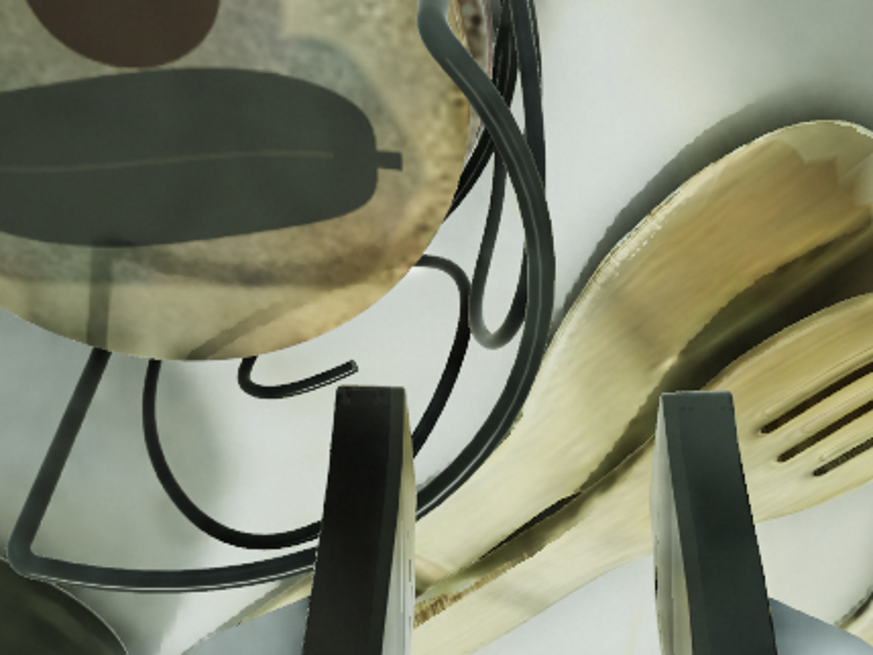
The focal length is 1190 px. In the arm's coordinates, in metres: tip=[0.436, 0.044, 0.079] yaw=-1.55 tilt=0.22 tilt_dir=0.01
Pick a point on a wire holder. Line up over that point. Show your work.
Wire holder: at (521, 155)
Where the gripper would land: (533, 312)
Gap right in the picture ~ -0.001 m
Gap up in the picture ~ 0.022 m
Picture right, in the arm's axes = (cos(yaw), sin(yaw)) = (cos(-1.55), sin(-1.55)) = (0.021, -1.000)
Picture up, in the arm's axes = (-sin(yaw), cos(yaw)) = (1.000, 0.021)
Move = gap right * picture right + gap up * picture up = -0.001 * (0.021, -1.000) + 0.022 * (1.000, 0.021) = (0.022, 0.001) m
Goal = tip + move = (0.436, 0.044) + (0.022, 0.001) = (0.458, 0.045) m
Length of the move = sqrt(0.022**2 + 0.001**2) = 0.022 m
Already lined up (within 0.02 m)? 0.022 >= 0.02, so no
